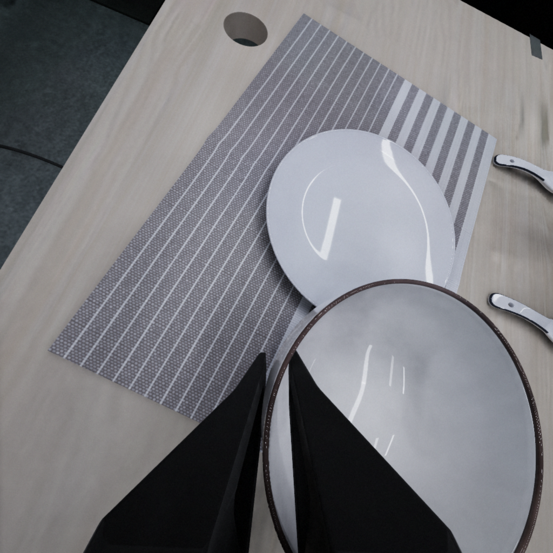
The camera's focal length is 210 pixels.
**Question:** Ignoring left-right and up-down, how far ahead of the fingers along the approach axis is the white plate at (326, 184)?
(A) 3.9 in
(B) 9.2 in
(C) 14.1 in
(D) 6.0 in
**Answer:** (D)

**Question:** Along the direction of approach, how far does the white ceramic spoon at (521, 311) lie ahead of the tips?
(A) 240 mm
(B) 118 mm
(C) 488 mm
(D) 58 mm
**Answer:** (B)

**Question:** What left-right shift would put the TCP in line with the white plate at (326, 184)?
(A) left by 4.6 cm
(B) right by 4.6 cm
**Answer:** (B)

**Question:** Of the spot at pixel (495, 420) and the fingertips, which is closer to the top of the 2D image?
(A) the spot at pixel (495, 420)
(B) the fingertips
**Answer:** (B)

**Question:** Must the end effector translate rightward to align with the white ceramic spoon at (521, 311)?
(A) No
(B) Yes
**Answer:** (B)

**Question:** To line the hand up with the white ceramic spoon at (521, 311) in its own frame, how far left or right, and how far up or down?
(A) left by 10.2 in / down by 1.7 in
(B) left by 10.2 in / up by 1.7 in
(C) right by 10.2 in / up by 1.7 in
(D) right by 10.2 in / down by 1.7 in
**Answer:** (D)

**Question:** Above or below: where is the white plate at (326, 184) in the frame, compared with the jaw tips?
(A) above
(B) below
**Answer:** (A)

